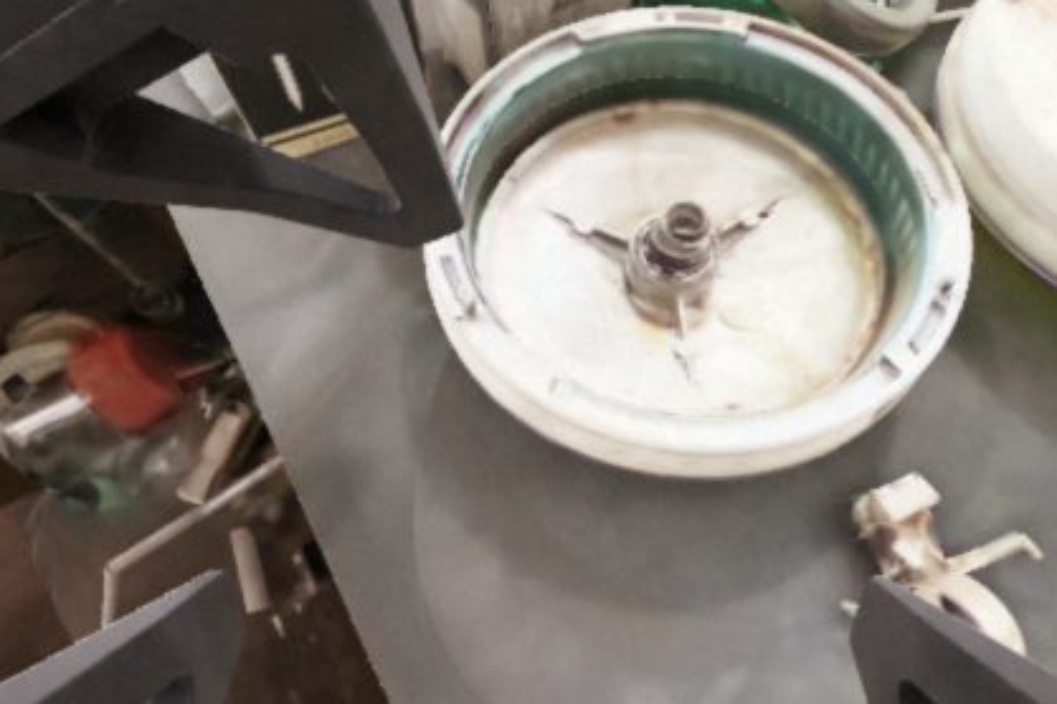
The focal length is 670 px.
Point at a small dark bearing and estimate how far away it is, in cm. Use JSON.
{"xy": [675, 224], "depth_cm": 27.4}
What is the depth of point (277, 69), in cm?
28.1
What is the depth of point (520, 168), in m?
0.298
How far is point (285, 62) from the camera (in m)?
0.280
